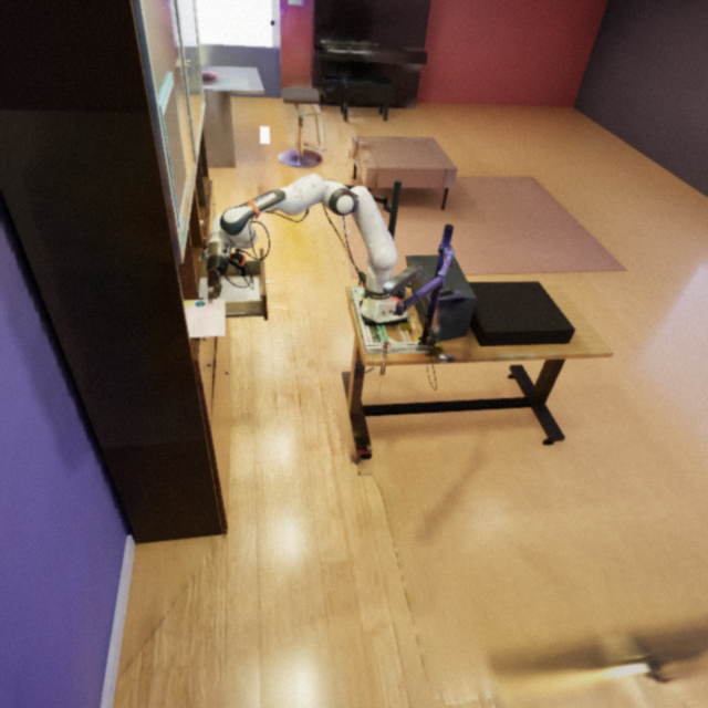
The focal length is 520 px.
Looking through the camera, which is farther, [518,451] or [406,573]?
[518,451]

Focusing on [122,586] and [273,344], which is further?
[273,344]

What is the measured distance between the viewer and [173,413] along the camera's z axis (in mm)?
1825

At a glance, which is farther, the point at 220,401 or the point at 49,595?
the point at 220,401

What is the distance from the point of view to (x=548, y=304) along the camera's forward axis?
2.61 metres

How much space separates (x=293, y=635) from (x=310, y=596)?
166 millimetres

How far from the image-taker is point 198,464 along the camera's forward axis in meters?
2.03

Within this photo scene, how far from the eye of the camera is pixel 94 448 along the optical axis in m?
1.90

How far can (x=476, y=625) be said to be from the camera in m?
2.18

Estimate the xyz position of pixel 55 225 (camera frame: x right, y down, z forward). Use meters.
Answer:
(-0.754, -0.326, 1.317)

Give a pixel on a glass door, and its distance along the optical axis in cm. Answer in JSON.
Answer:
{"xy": [175, 125], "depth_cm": 144.1}

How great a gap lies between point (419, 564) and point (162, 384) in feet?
4.65

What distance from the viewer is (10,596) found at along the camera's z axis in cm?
124.0

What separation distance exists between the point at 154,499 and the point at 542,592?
1727mm

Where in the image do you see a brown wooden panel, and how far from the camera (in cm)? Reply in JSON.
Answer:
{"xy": [207, 402], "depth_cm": 188.1}

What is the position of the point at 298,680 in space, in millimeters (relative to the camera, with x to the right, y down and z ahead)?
(-212, 1242, 1979)

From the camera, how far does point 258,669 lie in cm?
199.6

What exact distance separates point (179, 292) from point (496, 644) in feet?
6.08

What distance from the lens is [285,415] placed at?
296.9 cm
